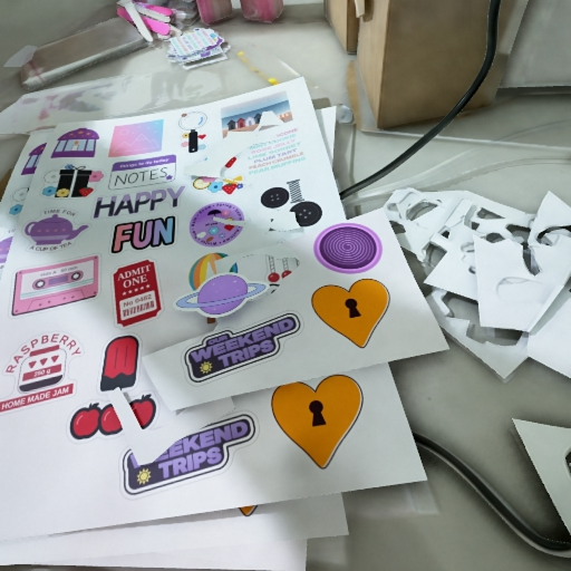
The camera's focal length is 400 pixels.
d(the surface at (377, 458), the white paper offcut near (502, 269)) (cm):
12
closer: the white paper offcut near (502, 269) or the black power cord near (428, 445):
black power cord
deeper of the surface at (244, 466) and the surface at (1, 410):
surface at (1, 410)
the surface at (377, 458) camera distance (cm):
16
the surface at (163, 405) depth value (cm):
19
the surface at (0, 335) depth from viewpoint (cm):
22
